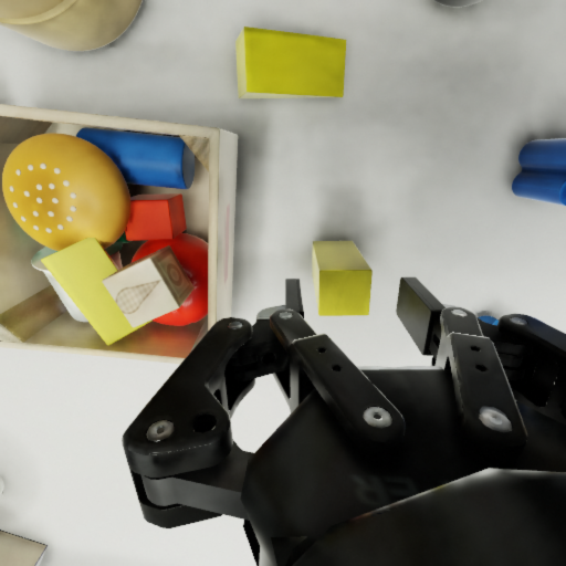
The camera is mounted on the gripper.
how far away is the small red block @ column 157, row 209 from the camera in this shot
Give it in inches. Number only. 7.5
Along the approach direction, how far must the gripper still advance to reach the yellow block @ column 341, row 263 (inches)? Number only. 0.8
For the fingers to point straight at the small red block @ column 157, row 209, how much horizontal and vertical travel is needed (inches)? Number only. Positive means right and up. (-4.2, 1.4)
